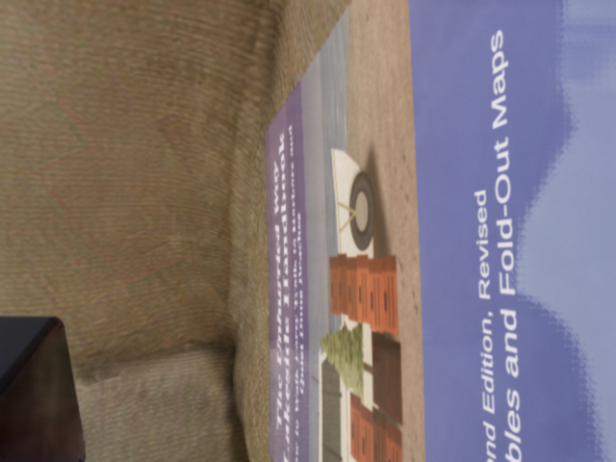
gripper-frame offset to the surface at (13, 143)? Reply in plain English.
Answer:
Measured from the fingertips in the tool frame, the surface at (13, 143) lies 0.184 m to the left, 0.035 m down and 0.275 m forward.
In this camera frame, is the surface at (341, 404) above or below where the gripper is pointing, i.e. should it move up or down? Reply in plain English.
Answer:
Down in the wrist-cam view.
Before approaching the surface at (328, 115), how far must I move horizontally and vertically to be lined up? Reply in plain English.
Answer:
Shift 0.000 m to the left and 0.014 m up.
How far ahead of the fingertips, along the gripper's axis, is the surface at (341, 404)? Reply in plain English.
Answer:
Close to 0.061 m.
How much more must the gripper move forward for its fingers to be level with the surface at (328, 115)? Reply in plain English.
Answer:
0.098 m.
